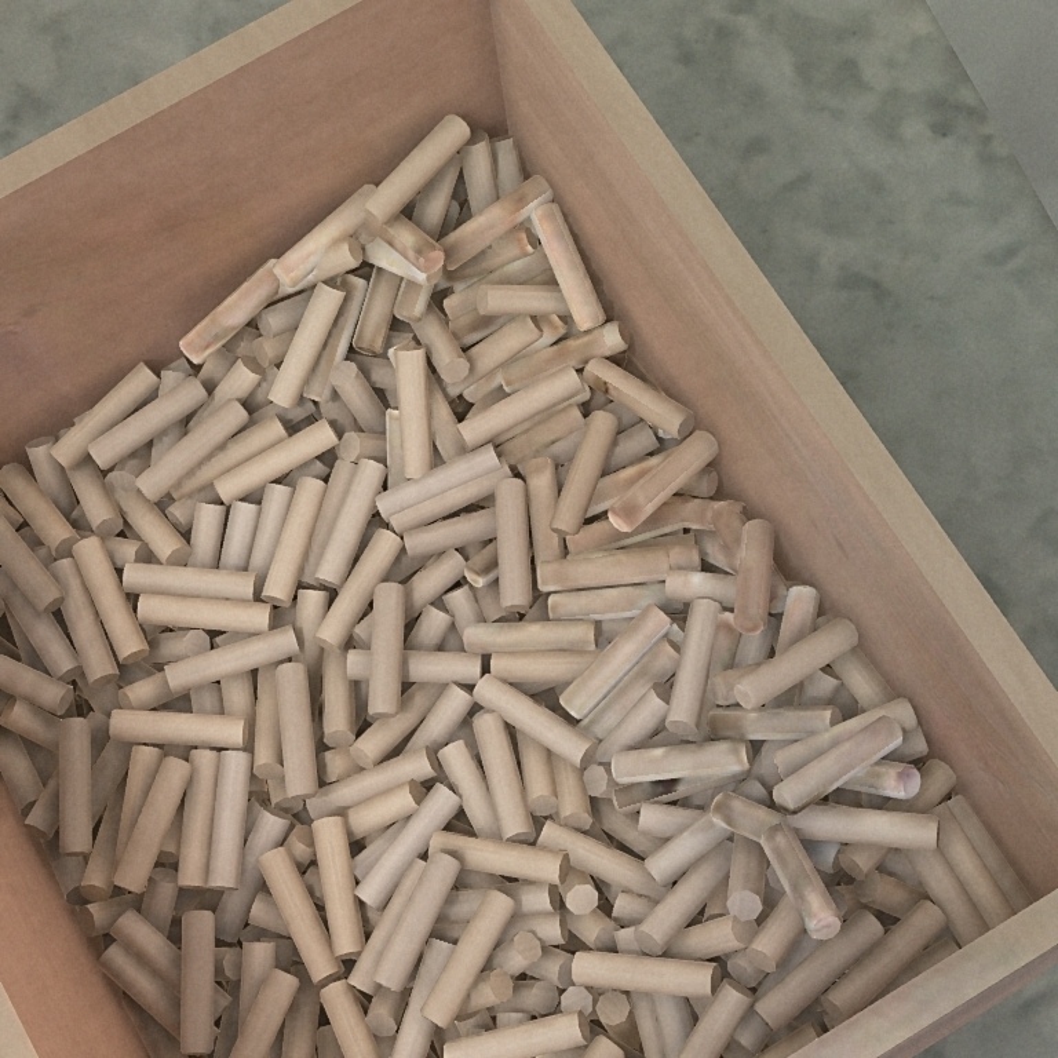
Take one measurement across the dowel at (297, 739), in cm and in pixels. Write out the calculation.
Actual size ≈ 4.1 cm
Edge pixels: (290, 662), (303, 798)
Size in the image = √((303 - 290)² + (798 - 662)²) = 137 px
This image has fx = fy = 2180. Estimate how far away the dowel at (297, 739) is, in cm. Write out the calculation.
Depth = focal length · actual size / size in the image = 2180 · 4.1 / 137 = 65.2 cm
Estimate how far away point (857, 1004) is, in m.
0.579
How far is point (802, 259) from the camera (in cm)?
81.2
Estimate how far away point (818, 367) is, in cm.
54.4
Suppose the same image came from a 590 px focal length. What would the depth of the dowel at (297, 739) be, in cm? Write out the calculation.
Depth = focal length · actual size / size in the image = 590 · 4.1 / 137 = 17.7 cm
